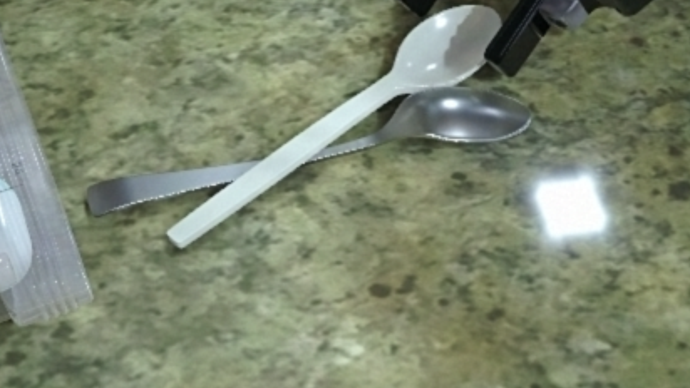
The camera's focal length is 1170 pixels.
The white plastic spoon at (x=436, y=57) lies at roughly 483 millimetres from the camera.
The metal spoon at (x=419, y=109) lies at roughly 443 millimetres from the camera.
The surface at (x=154, y=102) lies at roughly 466 millimetres from the camera.
The surface at (x=541, y=221) lies at roughly 424 millimetres from the camera.
The surface at (x=25, y=86) lies at roughly 472 millimetres from the camera.
